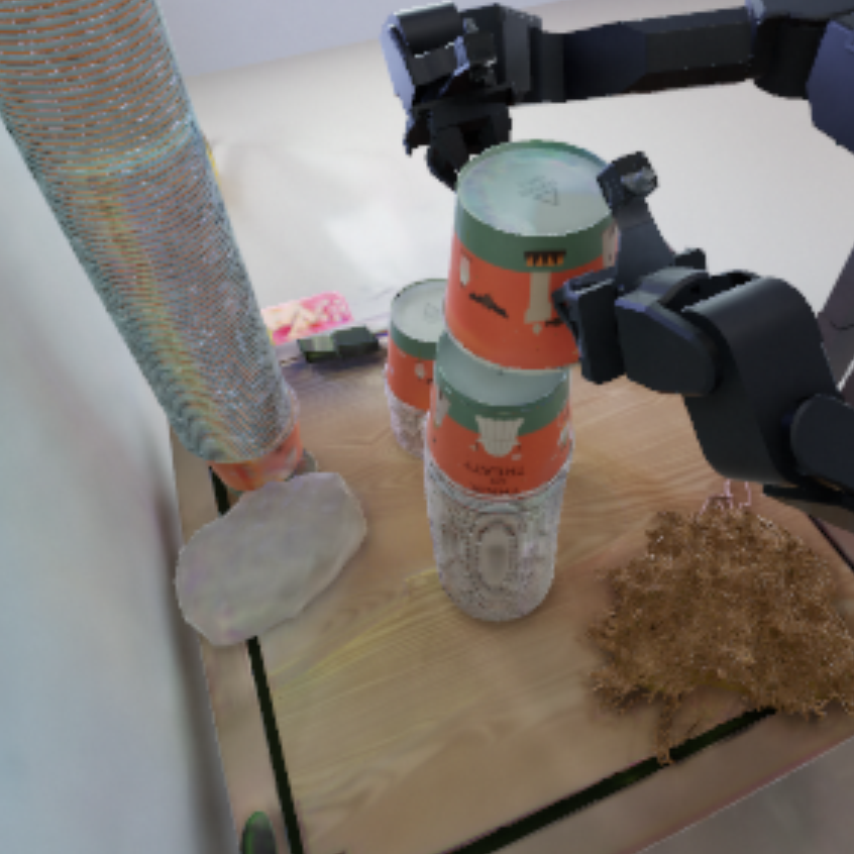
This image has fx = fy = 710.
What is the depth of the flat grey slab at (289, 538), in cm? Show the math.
Real size ≈ 27.5 cm
Opposite edges: (188, 620), (350, 490)
Size in pixels = √((350 - 188)² + (620 - 490)²) = 208 px
Distance = focal length · real size / size in pixels = 710 · 27.5 / 208 = 93.9 cm
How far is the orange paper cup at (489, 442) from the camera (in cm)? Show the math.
Real size ≈ 14.1 cm
Opposite edges: (430, 442), (569, 442)
Size in pixels = 569 - 430 = 139 px
Distance = focal length · real size / size in pixels = 710 · 14.1 / 139 = 72.0 cm
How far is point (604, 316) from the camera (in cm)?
45.8
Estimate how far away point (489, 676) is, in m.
0.92
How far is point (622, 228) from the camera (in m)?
0.44
